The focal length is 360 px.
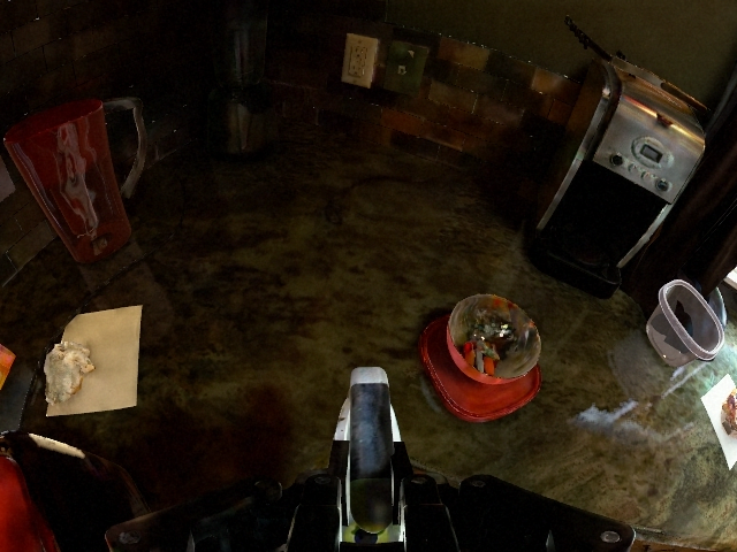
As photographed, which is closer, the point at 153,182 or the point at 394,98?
the point at 153,182

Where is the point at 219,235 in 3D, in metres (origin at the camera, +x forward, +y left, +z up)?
(0.553, 0.243, 0.067)

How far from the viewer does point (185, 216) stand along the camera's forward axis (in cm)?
57.4

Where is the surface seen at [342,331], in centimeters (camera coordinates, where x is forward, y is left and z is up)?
(46.2, 3.3, -7.2)

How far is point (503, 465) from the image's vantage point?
360mm

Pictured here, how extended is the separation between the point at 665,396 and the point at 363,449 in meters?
0.59

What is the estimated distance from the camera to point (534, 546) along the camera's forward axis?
7.8cm

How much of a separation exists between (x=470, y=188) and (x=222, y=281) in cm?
53.5

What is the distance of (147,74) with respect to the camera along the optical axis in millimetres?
547

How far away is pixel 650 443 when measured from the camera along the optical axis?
37.8 cm

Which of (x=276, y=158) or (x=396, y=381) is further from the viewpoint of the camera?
(x=276, y=158)

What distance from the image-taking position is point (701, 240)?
502 millimetres

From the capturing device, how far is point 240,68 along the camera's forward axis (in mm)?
582

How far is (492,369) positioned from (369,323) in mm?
171

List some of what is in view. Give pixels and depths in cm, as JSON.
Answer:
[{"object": "clear plastic container", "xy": [669, 342], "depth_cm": 45.4}, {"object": "square napkin", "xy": [113, 385], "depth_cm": 35.3}, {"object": "bowl", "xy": [479, 317], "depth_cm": 46.4}]

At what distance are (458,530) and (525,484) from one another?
333mm

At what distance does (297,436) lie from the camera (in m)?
0.36

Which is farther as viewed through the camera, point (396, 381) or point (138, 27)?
point (138, 27)
